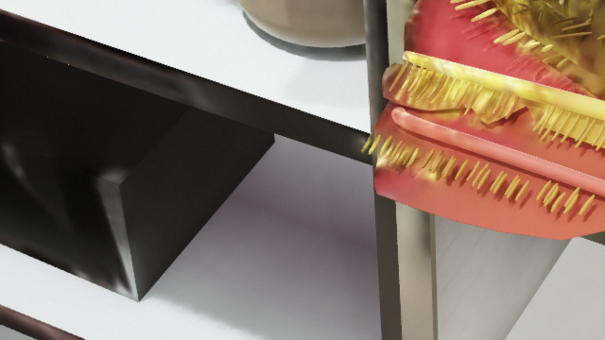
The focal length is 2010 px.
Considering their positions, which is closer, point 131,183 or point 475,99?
point 475,99

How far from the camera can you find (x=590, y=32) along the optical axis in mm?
1061

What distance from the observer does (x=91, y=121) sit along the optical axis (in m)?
1.59

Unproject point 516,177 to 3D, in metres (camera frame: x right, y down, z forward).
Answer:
(0.112, 0.004, 1.051)

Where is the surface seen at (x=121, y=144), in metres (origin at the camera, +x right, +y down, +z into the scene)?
(-0.141, -0.020, 1.566)

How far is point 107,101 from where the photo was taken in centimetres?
160.5

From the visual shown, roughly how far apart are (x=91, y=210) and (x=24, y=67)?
0.486 ft

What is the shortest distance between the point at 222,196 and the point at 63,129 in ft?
0.57

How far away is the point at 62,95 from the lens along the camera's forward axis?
1613mm

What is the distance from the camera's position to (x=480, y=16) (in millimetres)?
1095

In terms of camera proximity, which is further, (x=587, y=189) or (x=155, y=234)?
(x=155, y=234)

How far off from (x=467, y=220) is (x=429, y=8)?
14.6cm

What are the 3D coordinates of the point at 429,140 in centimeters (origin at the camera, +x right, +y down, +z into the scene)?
(6.8, -1.6, 108.3)

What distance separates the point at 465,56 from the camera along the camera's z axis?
3.647 ft

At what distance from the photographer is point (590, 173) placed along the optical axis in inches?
41.42

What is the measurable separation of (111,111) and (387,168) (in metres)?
0.55

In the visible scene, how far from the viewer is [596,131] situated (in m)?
1.06

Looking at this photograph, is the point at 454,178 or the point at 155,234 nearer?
the point at 454,178

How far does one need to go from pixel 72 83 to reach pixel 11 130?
0.228ft

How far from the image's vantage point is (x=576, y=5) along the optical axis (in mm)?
1068

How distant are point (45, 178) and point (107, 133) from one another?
6.0cm
